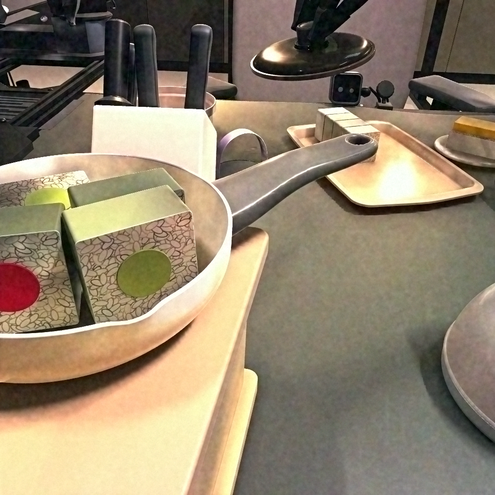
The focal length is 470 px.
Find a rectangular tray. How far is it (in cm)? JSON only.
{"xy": [402, 171], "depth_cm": 53.7}
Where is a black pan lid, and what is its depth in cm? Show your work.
Location: (319, 60)
Endpoints: (251, 60), (370, 40)
Apparent span = sqrt((370 - 251)**2 + (60 - 40)**2) = 121 px
True span ~ 11.4 cm
Depth = focal length * true span / apparent span = 470 * 11.4 / 121 = 44.3 cm
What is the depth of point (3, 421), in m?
0.135
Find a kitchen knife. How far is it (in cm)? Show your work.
Location: (143, 68)
Endpoints: (135, 67), (157, 65)
Apparent span = sqrt((157 - 135)**2 + (67 - 65)**2) = 22 px
True span ~ 1.3 cm
Depth = focal length * true span / apparent span = 470 * 1.3 / 22 = 27.8 cm
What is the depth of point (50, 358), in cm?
12.5
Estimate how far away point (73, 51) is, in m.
0.868
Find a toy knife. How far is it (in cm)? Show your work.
Location: (198, 46)
Endpoints: (188, 66), (208, 68)
Apparent span = sqrt((208 - 188)**2 + (68 - 66)**2) = 20 px
True span ~ 1.3 cm
Depth = focal length * true span / apparent span = 470 * 1.3 / 20 = 30.6 cm
